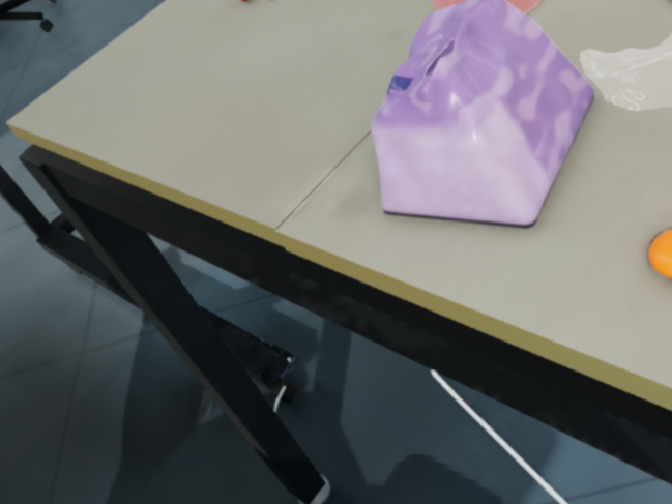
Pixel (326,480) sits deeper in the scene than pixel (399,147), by 79.3 cm.
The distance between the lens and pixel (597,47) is 47.3 cm.
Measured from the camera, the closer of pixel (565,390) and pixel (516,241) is pixel (565,390).
